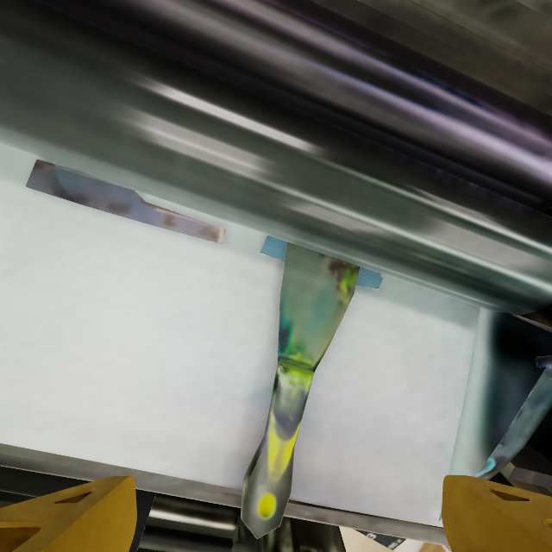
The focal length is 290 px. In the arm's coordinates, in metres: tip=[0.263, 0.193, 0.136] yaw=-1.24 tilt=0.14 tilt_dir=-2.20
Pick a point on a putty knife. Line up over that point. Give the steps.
Putty knife: at (317, 282)
Spot straight below the gripper: (263, 293)
Error right in the image ≈ 0.043 m
Error up in the image ≈ 0.008 m
Image right, in the arm's axes = (cos(yaw), sin(yaw)) = (cos(-1.24), sin(-1.24)) = (0.325, -0.946)
Image up, in the arm's axes = (-sin(yaw), cos(yaw)) = (0.946, 0.325)
Move = error right × image right + error up × image up = 0.043 × (0.325, -0.946) + 0.008 × (0.946, 0.325) = (0.022, -0.038) m
Target = tip + move = (0.263, 0.193) + (0.022, -0.038) = (0.285, 0.155) m
Length of the move = √(0.022² + (-0.038)²) = 0.044 m
Lined up to begin with (within 0.02 m)? 0.044 ≥ 0.02, so no
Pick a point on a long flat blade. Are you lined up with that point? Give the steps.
Long flat blade: at (95, 189)
Spot straight below the gripper: (263, 293)
Error right in the image ≈ -0.121 m
Error up in the image ≈ 0.079 m
Image right, in the arm's axes = (cos(yaw), sin(yaw)) = (cos(-1.24), sin(-1.24)) = (0.325, -0.946)
Image up, in the arm's axes = (-sin(yaw), cos(yaw)) = (0.946, 0.325)
Move = error right × image right + error up × image up = -0.121 × (0.325, -0.946) + 0.079 × (0.946, 0.325) = (0.035, 0.140) m
Target = tip + move = (0.263, 0.193) + (0.035, 0.140) = (0.298, 0.333) m
Length of the move = √(0.035² + 0.140²) = 0.144 m
Lined up (within 0.02 m)? 0.144 ≥ 0.02, so no
